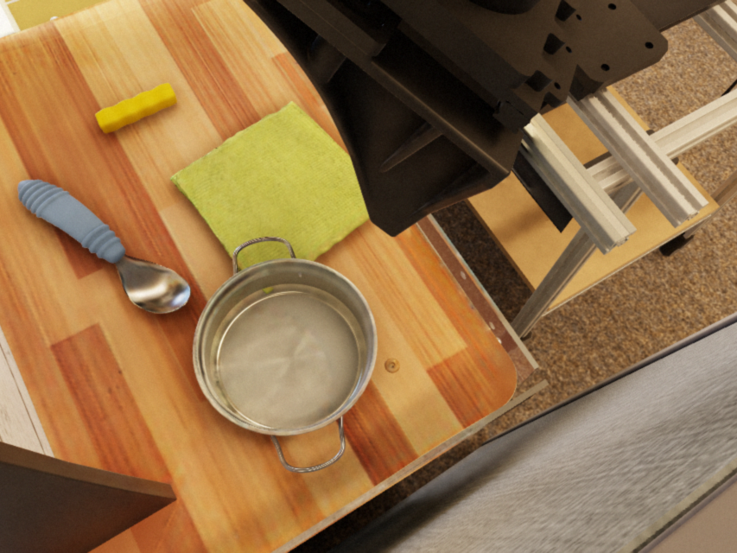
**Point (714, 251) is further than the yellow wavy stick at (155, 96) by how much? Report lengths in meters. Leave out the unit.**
0.588

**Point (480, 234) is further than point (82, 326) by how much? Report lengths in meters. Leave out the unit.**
0.633

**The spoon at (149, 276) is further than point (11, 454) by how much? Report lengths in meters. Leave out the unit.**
0.205

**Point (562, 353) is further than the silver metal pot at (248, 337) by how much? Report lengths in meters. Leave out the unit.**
0.561

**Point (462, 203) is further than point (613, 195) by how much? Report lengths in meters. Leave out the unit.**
0.482

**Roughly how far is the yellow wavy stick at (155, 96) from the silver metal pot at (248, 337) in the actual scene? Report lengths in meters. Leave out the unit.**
0.177

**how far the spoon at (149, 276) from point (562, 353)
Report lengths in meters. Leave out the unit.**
0.692

